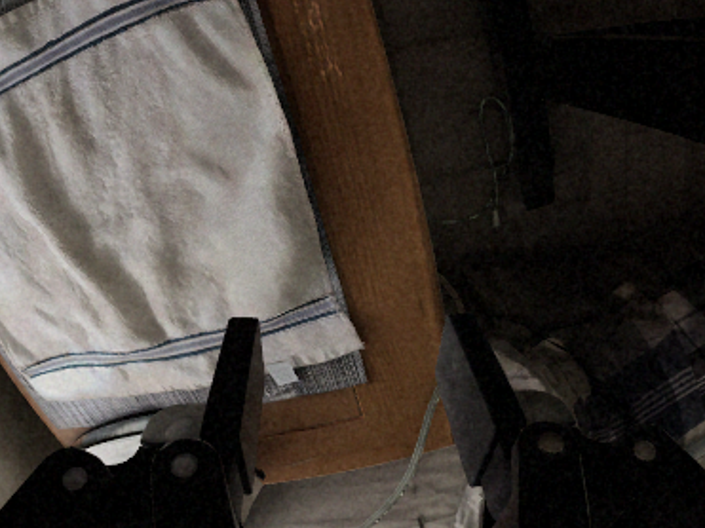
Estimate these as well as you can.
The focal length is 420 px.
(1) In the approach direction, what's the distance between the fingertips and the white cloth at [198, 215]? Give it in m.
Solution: 0.163 m
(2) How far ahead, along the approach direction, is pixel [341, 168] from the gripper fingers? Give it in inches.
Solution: 6.8 in
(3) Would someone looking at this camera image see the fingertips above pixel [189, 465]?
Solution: Yes
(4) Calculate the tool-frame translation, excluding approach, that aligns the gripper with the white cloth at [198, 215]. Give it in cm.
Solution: Left 8.7 cm, then down 3.3 cm
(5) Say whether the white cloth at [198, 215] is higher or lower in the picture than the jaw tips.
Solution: Higher
